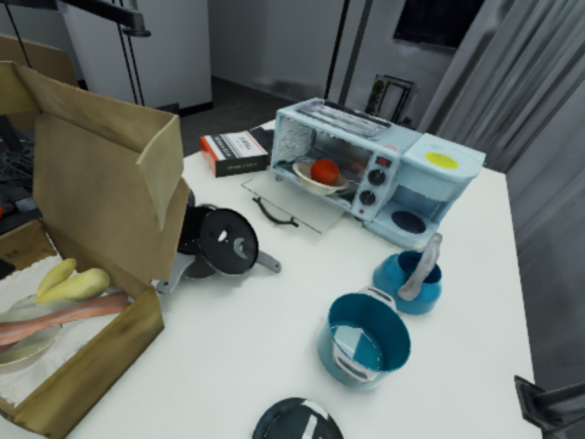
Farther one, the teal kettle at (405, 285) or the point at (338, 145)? I'd go with the point at (338, 145).
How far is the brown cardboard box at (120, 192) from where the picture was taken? 30.6 cm from the camera.
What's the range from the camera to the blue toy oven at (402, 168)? About 52.7 cm from the camera.
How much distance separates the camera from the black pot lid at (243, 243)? Maybe 46.3 cm.
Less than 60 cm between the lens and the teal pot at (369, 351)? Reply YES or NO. YES
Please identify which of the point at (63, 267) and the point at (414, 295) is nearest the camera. The point at (63, 267) is closer.
